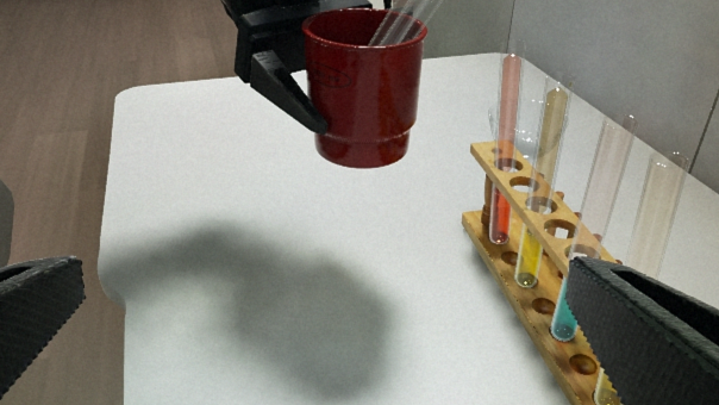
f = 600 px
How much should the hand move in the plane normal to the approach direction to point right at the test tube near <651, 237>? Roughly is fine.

15 centimeters right and 5 centimeters down

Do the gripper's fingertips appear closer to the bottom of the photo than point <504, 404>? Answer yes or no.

no

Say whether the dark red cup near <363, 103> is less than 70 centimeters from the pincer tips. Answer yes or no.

yes

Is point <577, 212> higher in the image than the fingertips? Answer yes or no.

yes

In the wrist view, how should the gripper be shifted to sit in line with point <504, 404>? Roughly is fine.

9 centimeters right and 19 centimeters down

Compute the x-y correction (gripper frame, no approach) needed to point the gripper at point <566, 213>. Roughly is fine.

14 centimeters right and 8 centimeters down

